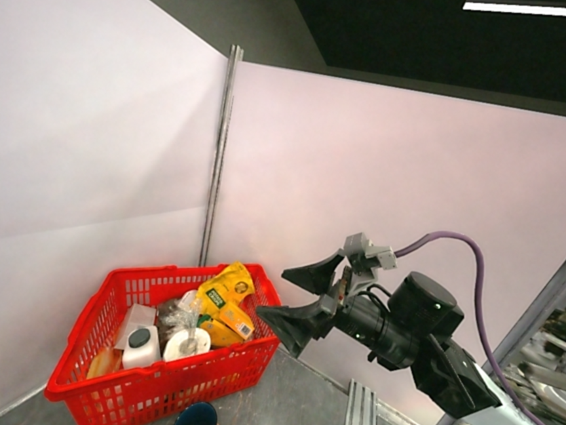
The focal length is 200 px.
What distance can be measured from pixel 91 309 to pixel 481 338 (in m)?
0.742

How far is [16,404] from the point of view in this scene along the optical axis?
515 mm

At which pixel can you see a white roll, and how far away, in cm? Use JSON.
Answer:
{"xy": [187, 337], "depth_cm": 51.4}

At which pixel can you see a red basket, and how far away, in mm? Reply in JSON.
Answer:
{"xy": [178, 380], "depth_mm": 458}

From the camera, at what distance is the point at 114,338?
555mm

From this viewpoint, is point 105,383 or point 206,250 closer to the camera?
point 105,383

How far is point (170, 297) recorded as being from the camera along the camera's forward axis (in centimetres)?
68.2

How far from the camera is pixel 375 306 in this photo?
259 mm

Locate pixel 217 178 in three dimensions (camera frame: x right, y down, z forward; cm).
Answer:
(-22.9, -12.0, 74.3)

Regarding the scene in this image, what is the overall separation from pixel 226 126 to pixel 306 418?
932 millimetres

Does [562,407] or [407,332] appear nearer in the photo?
[407,332]

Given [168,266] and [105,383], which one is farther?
[168,266]

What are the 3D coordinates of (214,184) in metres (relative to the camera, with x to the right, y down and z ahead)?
(-0.240, -0.096, 0.747)

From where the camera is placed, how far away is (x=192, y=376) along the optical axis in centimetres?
46.8

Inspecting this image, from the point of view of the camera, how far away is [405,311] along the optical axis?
224 millimetres

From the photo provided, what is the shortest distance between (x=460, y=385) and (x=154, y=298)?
76.1 cm

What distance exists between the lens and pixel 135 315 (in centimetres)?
61.0

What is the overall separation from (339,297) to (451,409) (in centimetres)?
18.0

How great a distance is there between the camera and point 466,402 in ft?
0.634
